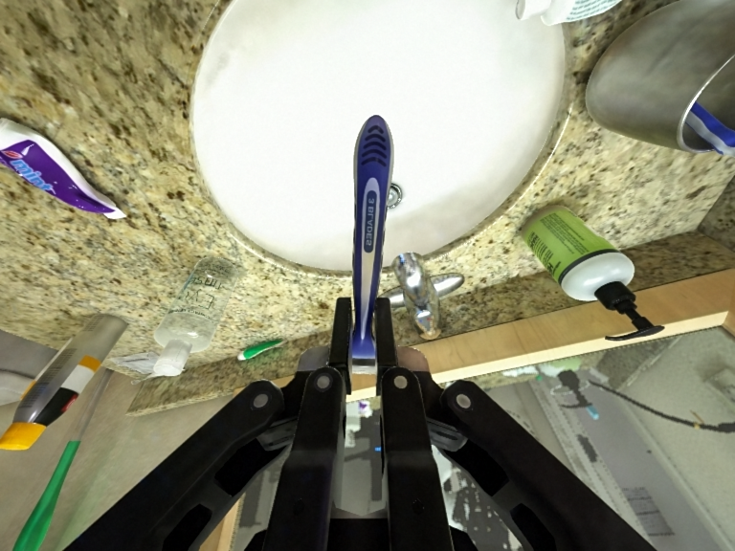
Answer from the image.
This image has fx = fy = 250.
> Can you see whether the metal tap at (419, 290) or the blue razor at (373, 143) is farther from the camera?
The metal tap.
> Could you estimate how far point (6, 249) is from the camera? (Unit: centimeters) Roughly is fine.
Around 33 centimeters.
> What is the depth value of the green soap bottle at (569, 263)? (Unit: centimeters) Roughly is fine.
Around 29 centimeters.
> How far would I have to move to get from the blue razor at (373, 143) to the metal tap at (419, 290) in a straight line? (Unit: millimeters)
Around 245 millimeters.
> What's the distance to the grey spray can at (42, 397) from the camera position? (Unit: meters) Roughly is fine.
Around 0.34 meters.
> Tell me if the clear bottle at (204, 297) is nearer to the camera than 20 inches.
Yes.
